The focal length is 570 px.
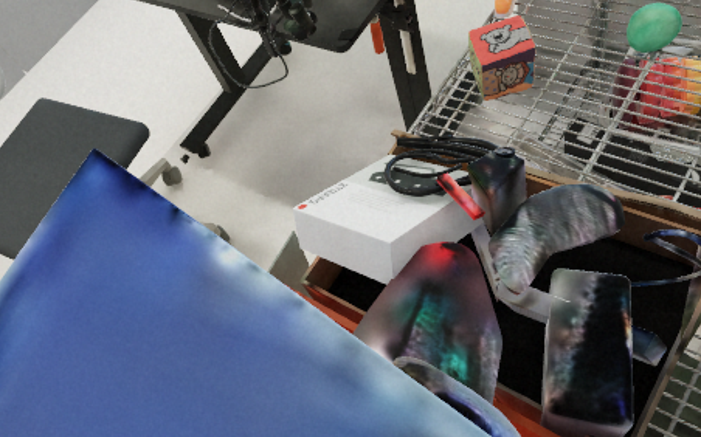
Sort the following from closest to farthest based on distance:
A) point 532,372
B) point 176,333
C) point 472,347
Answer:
1. point 176,333
2. point 472,347
3. point 532,372

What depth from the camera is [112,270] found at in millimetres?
276

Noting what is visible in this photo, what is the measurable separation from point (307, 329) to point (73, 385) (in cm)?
11.7

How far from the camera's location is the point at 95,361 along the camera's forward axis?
0.258 metres

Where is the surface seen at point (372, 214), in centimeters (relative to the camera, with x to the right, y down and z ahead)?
(1.8, -0.1, 52.5)

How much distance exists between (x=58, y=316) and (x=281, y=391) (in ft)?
0.412

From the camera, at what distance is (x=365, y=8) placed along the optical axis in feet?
3.482

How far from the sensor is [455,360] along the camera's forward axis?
444 millimetres

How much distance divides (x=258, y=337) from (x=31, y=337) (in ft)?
0.399

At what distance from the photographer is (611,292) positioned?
47.0 centimetres

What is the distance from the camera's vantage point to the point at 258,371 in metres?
0.237

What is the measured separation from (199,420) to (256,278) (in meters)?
0.066

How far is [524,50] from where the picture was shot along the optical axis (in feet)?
2.811

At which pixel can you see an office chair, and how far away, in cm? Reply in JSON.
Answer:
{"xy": [62, 138], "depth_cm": 155.0}

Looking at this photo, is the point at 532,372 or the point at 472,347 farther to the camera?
the point at 532,372

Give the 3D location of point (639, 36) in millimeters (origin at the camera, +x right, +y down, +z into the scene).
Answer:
(410, -256, 871)

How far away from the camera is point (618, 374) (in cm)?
43.0

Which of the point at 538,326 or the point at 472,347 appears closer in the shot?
the point at 472,347
